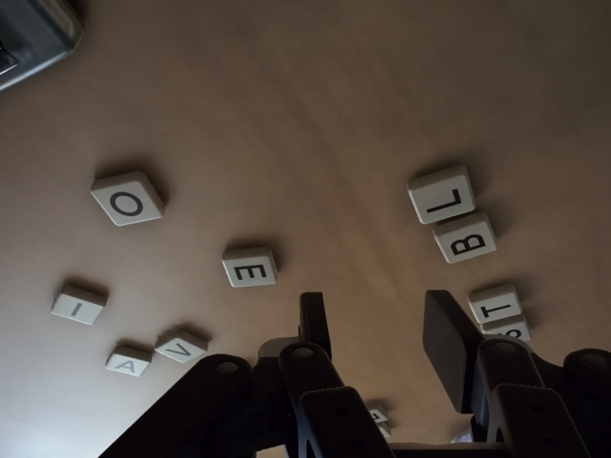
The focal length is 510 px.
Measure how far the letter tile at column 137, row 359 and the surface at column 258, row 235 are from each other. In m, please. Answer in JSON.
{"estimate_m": 0.105}

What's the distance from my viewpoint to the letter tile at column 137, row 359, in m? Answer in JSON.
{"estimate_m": 0.244}

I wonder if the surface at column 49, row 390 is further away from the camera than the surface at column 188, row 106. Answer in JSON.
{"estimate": true}

